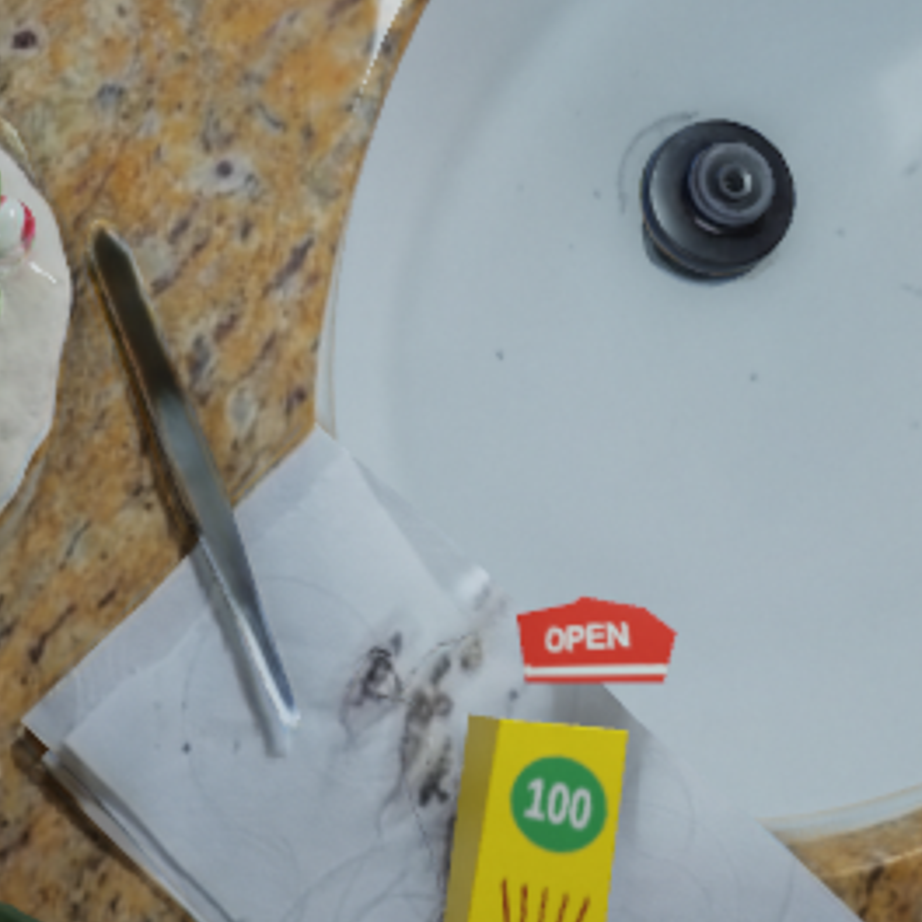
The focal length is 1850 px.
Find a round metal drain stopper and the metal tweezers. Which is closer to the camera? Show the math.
Round metal drain stopper: at (700, 190), depth ≈ 57.1 cm
Metal tweezers: at (211, 522), depth ≈ 39.6 cm
Compare the depths: 39.6 < 57.1
Closer: metal tweezers
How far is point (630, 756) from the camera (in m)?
0.401
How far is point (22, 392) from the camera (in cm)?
39.0
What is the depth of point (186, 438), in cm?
39.9
